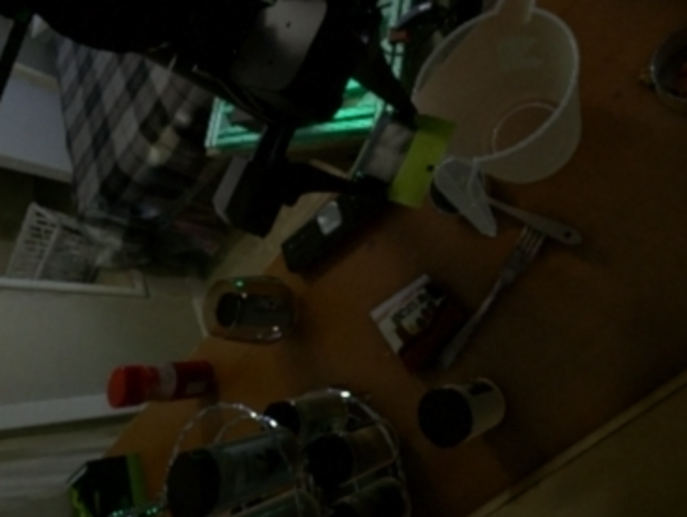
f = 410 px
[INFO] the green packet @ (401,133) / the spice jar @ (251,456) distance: 258 mm
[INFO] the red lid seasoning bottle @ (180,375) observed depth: 627 mm
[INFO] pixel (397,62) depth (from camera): 603 mm
